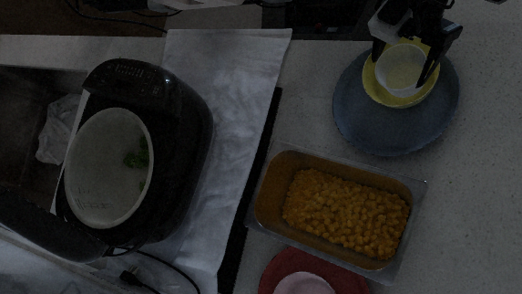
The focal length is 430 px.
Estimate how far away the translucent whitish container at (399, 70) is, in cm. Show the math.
Physical size ≈ 8.2 cm
Edges: (397, 96), (402, 43)
Size in the image = sqrt((402 - 397)^2 + (96 - 43)^2) = 53 px
Depth = focal length * physical size / size in the image = 430 * 8.2 / 53 = 66.5 cm
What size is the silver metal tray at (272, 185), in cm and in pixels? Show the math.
Physical size ≈ 25.6 cm
Edges: (257, 179), (411, 235)
Size in the image = sqrt((411 - 257)^2 + (235 - 179)^2) = 164 px
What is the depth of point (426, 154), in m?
0.70
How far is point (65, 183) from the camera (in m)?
0.86
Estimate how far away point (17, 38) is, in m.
1.36
